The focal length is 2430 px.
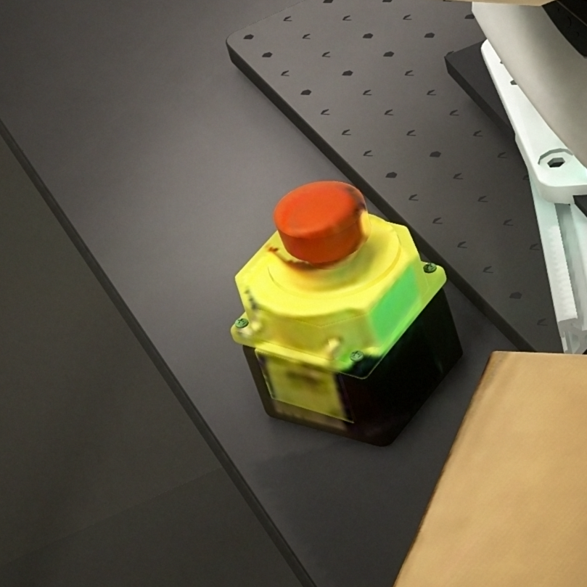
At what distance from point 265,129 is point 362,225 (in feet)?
0.88

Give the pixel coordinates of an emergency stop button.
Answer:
[363, 281]

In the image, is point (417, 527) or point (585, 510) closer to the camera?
point (585, 510)

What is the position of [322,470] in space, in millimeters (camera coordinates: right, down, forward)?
(13, 79, 1085)

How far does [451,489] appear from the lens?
726mm

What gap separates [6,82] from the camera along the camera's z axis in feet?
4.73

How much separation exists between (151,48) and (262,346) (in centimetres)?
38.7

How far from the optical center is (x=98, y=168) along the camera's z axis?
1.34 meters

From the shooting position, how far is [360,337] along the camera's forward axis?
106.2 centimetres

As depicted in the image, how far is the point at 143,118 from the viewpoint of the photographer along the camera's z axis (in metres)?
1.37

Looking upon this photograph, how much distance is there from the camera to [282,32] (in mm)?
1370

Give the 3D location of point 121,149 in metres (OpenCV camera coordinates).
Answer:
(-0.095, -0.080, 1.348)

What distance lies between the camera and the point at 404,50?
52.09 inches

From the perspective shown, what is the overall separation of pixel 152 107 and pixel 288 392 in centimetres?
32.6

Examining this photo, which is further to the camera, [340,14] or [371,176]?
[340,14]

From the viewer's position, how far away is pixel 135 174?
1.32 m

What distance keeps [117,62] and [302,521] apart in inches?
17.66

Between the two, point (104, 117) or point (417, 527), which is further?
point (104, 117)
